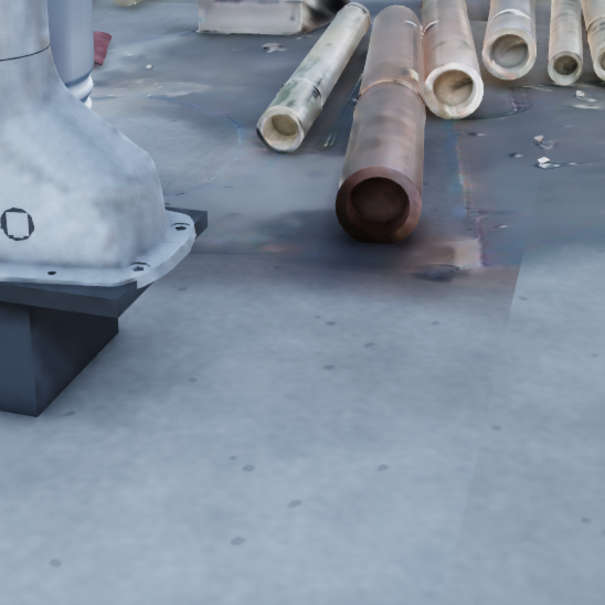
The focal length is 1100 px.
farther from viewpoint the cut bamboo tube at column 602, row 11 vs the point at column 0, row 84: the cut bamboo tube at column 602, row 11
the block at column 258, row 14 observed depth: 6.1 feet
distance between the cut bamboo tube at column 602, row 11 and the block at column 258, row 14: 1.9 feet
